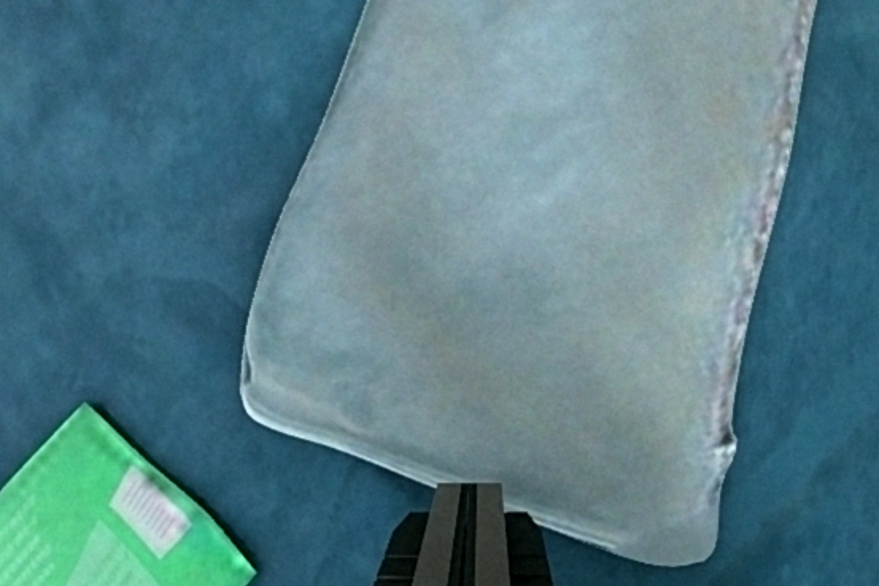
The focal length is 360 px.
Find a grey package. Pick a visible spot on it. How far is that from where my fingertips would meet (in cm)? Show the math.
Where the fingertips would meet: pixel (468, 552), depth ~ 7.0 cm
Grey package: pixel (528, 229), depth ~ 12.7 cm
Ahead = object depth - fingertip depth = 12.7 - 7.0 = 5.7 cm
Right of the fingertips ~ 1.8 cm
Down from the fingertips ~ -6.7 cm
Straight-line distance = sqrt(ahead**2 + right**2 + down**2) = sqrt(5.7**2 + 1.8**2 + (-6.7)**2) = 9.0 cm
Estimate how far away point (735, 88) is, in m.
0.128
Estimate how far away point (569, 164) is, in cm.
12.7
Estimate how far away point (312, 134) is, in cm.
15.3
